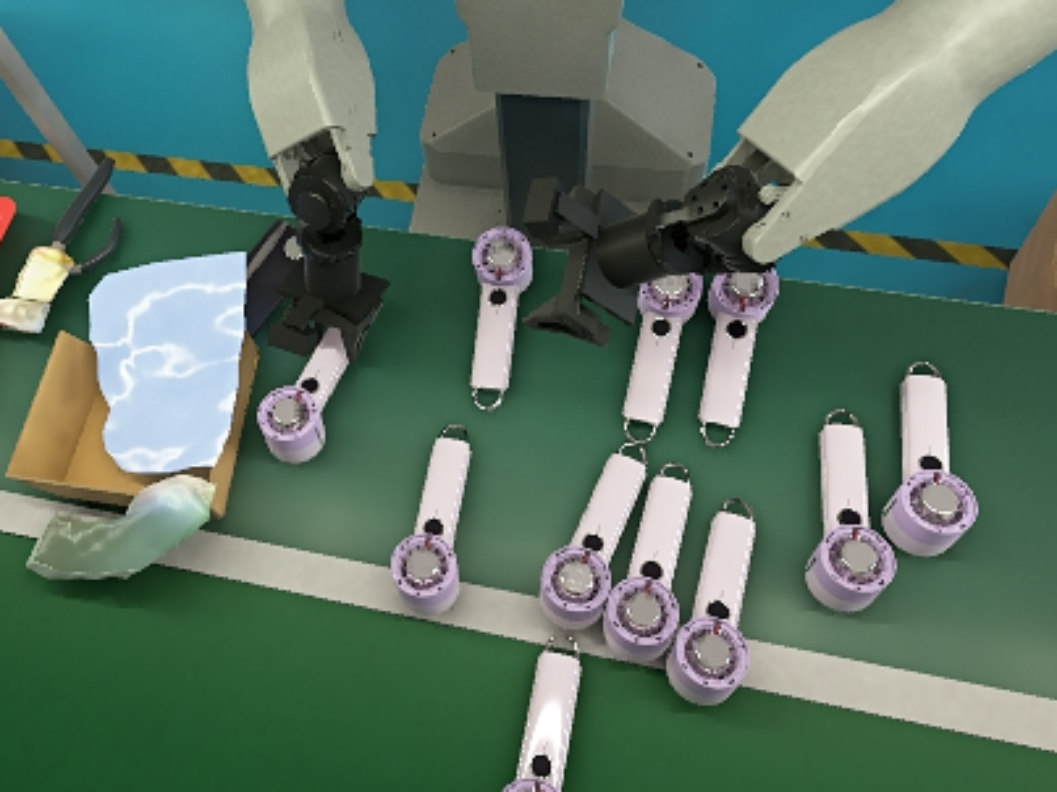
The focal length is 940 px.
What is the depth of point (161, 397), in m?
1.047
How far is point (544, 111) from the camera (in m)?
1.227
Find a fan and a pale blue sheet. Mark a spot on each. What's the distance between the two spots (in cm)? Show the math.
Fan: pixel (284, 420), depth ≈ 97.9 cm
Pale blue sheet: pixel (145, 316), depth ≈ 107.9 cm
Gap in the image plane ≈ 20.5 cm
Depth gap = 107.9 - 97.9 = 10.0 cm
Straight-line distance = sqrt(gap in the image plane^2 + depth gap^2) = sqrt(20.5^2 + 10.0^2) = 22.8 cm
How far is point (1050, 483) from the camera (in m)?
0.905
